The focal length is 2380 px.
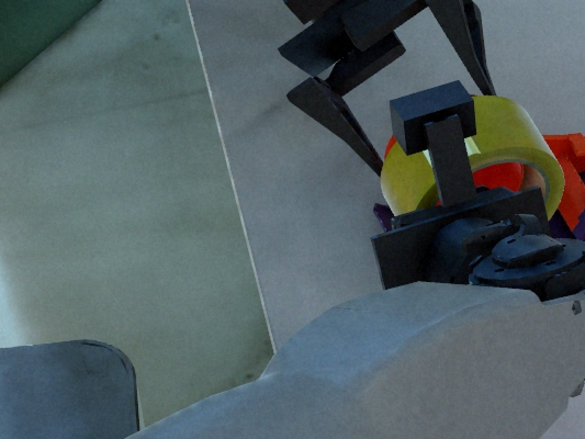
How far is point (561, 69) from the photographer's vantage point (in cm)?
161.8

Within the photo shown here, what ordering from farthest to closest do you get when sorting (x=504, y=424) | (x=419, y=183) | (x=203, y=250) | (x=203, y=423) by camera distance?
(x=203, y=250)
(x=419, y=183)
(x=504, y=424)
(x=203, y=423)

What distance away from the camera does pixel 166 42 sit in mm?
2733

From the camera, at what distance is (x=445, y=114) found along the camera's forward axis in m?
1.32

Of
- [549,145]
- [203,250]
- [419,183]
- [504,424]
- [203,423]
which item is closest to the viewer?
[203,423]

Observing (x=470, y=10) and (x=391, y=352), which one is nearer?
(x=391, y=352)

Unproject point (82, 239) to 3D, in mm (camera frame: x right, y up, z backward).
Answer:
(-224, -22, -2543)

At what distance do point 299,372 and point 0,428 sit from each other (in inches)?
38.83

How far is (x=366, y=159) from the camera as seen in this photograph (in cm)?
146.9

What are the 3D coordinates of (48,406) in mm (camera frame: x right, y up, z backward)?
(-213, -164, -2085)

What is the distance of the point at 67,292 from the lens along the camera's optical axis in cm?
249.6

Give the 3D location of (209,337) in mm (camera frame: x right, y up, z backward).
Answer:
(-86, -121, -2447)

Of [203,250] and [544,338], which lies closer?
[544,338]

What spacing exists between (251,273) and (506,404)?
1.35 meters

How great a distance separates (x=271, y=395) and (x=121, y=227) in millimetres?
1463

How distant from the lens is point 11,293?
249.9 cm

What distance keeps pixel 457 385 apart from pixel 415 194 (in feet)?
0.99

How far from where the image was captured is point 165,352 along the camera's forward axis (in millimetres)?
2437

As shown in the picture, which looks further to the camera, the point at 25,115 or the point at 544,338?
the point at 25,115

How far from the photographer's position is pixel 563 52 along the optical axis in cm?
162.9

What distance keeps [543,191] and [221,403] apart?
1.375 ft

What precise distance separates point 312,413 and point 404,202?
1.169ft

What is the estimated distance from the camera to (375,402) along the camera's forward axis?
1.11 m
